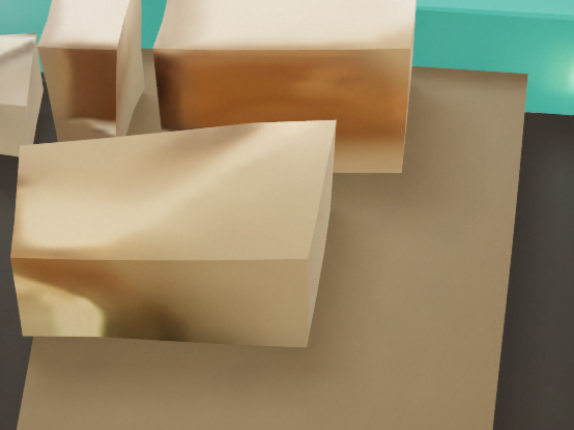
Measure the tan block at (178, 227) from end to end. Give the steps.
True span ~ 10.4 cm
Endpoints: (14, 220), (326, 234)
Span in the image = sqrt((326 - 14)**2 + (234 - 220)**2) = 312 px
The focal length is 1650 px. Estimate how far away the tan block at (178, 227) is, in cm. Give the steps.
Depth = focal length * true span / span in the image = 1650 * 10.4 / 312 = 55.0 cm
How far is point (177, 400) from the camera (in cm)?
53.7
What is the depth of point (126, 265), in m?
0.536
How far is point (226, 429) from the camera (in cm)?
52.6
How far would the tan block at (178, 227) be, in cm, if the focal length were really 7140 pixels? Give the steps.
Depth = focal length * true span / span in the image = 7140 * 10.4 / 312 = 238.0 cm
